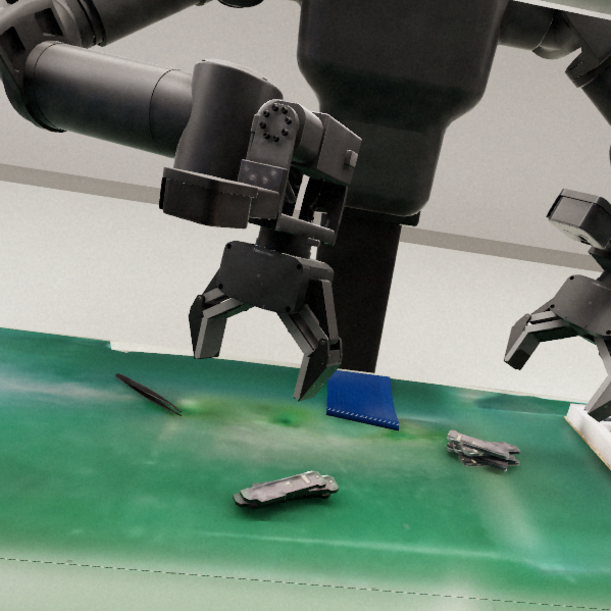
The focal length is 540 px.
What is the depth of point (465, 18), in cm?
66.0
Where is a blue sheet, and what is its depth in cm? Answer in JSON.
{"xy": [360, 400], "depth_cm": 69.8}
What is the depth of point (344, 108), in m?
0.72
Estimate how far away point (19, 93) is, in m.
0.48
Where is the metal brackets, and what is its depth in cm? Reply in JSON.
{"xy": [309, 478], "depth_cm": 49.7}
